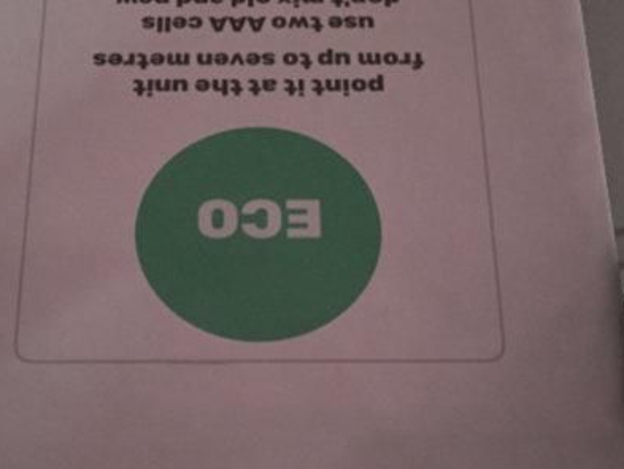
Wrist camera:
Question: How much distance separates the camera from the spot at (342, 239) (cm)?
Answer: 8.0 centimetres

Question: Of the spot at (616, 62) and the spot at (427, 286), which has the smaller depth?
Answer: the spot at (427, 286)

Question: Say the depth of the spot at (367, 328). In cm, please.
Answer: 7.7 centimetres

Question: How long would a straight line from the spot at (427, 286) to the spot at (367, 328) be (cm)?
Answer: 0.5 centimetres

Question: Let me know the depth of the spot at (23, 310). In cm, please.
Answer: 7.6 centimetres

